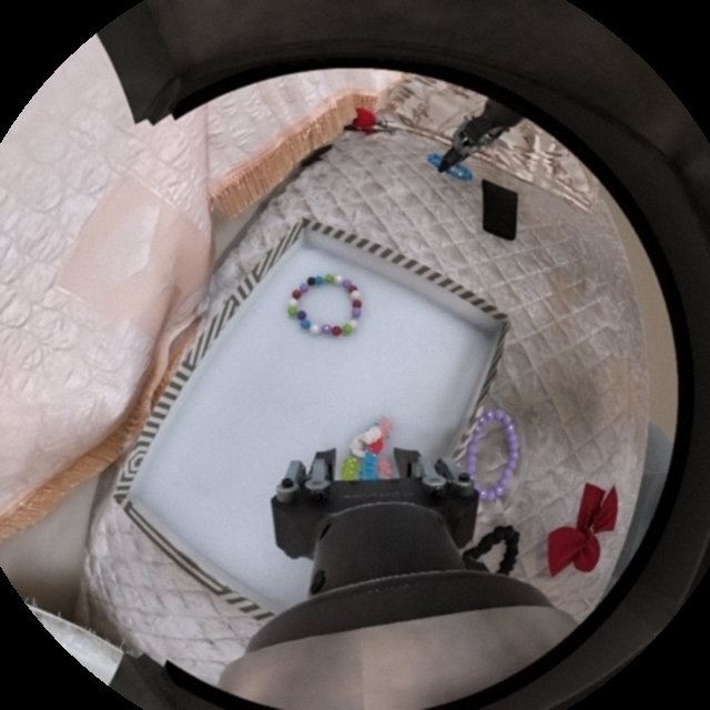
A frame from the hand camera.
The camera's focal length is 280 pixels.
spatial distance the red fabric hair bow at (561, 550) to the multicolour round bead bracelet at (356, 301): 32 centimeters
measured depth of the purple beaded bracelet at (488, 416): 23 centimeters
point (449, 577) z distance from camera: 4 centimeters
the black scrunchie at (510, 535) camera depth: 19 centimeters
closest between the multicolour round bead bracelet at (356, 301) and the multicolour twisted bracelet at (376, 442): the multicolour twisted bracelet
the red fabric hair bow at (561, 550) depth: 17 centimeters
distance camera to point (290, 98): 23 centimeters
